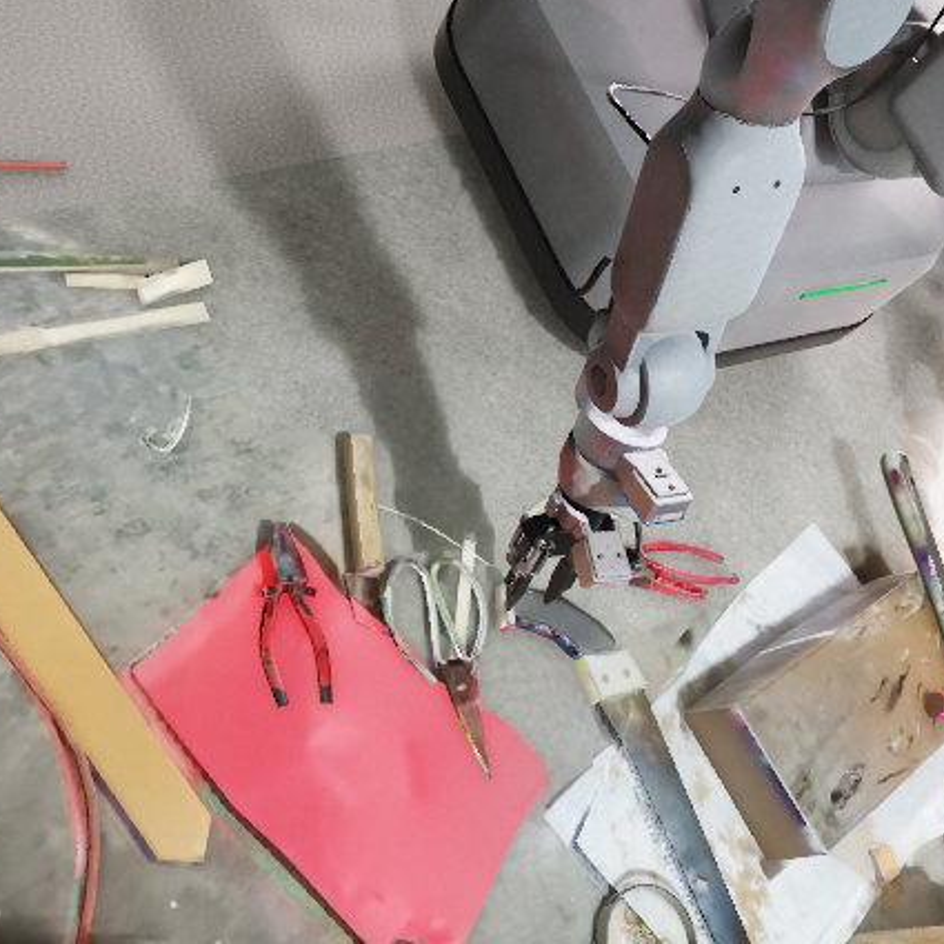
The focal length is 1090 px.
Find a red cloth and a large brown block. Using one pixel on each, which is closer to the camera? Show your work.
Red cloth: at (400, 871), depth ≈ 98.7 cm
Large brown block: at (802, 734), depth ≈ 114.9 cm
Depths: 98.7 < 114.9
Closer to the camera: red cloth
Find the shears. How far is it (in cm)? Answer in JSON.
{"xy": [449, 671], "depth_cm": 109.2}
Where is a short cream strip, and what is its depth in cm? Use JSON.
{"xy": [181, 280], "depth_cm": 116.2}
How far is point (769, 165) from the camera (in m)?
0.720
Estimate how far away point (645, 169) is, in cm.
76.1
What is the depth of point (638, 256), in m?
0.790
